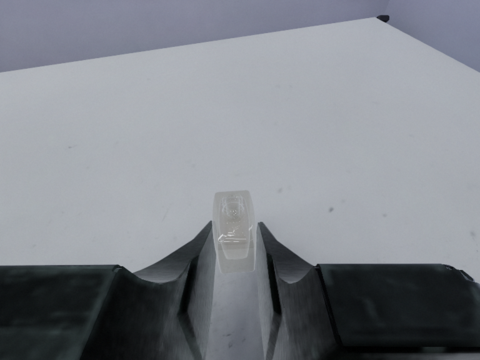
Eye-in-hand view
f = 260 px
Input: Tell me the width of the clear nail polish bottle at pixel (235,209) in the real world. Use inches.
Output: 0.8
